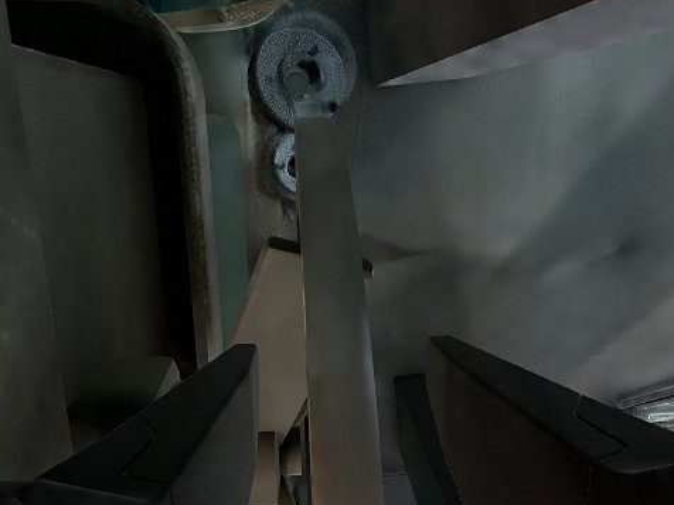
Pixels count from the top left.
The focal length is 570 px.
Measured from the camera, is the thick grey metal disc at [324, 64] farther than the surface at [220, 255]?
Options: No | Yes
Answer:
Yes
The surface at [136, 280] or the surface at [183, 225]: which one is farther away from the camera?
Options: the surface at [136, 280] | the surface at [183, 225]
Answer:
the surface at [183, 225]
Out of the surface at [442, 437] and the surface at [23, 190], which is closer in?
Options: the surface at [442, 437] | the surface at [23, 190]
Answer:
the surface at [442, 437]
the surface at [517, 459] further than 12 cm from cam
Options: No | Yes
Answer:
No
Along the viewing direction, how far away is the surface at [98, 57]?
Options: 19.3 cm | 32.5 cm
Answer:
32.5 cm
